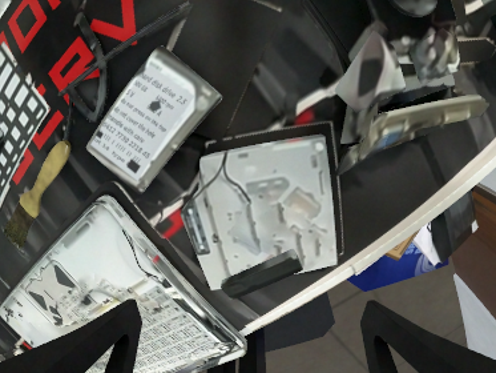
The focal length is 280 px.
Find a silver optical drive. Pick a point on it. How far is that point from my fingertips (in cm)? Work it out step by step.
Where the fingertips would meet: at (252, 316), depth: about 10.6 cm
Silver optical drive: at (233, 205), depth: about 23.4 cm
Ahead = object depth - fingertip depth = 23.4 - 10.6 = 12.8 cm
Right of the fingertips: about -1.5 cm
Down from the fingertips: about -5.0 cm
Total distance = sqrt(ahead^2 + right^2 + down^2) = sqrt(12.8^2 + (-1.5)^2 + (-5.0)^2) = 13.8 cm
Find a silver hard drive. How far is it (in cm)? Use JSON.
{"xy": [154, 103], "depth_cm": 19.6}
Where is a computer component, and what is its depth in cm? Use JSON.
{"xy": [426, 41], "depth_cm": 14.3}
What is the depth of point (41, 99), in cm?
19.4
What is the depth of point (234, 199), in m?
0.232
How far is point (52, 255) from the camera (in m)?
0.253
